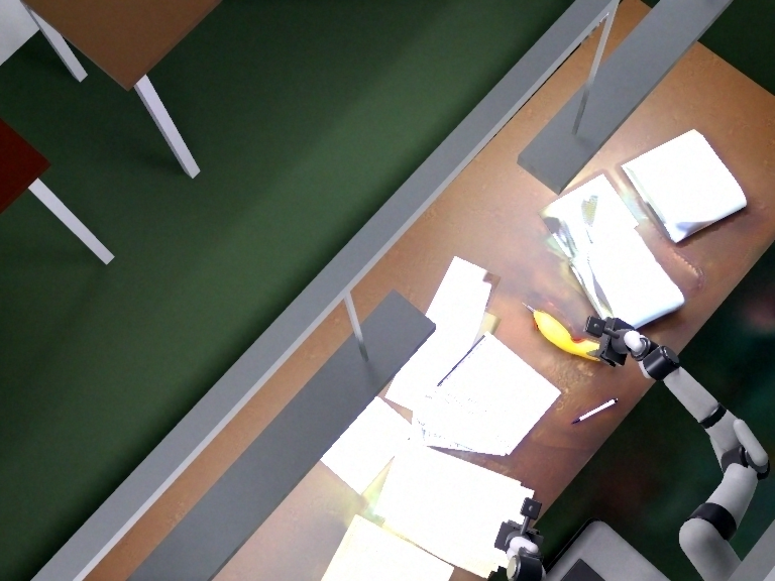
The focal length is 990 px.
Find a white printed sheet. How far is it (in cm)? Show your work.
Pixel: (514, 392)
Edges: (459, 360), (534, 423)
Apparent span = √((534 - 459)² + (423 - 360)²) = 98 px
Actual span ≈ 24.7 cm
Depth = focal length · actual span / apparent span = 990 · 24.7 / 98 = 249.5 cm
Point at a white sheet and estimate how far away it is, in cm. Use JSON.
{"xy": [456, 297], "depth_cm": 258.2}
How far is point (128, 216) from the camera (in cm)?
358.6
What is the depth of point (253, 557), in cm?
241.7
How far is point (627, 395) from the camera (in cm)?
249.0
